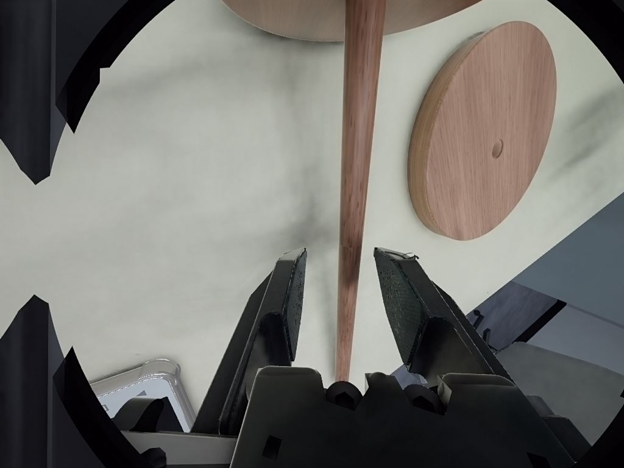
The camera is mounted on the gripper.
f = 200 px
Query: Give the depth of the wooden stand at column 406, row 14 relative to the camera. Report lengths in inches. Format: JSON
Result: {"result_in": 2.9}
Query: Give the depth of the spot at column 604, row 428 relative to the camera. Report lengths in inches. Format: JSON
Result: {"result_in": 7.4}
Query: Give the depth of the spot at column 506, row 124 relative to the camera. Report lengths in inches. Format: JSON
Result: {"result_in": 5.6}
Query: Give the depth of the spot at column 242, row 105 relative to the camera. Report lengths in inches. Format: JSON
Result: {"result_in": 3.6}
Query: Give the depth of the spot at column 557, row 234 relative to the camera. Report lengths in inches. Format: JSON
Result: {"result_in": 11.2}
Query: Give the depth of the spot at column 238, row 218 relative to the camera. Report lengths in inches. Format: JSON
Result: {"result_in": 4.1}
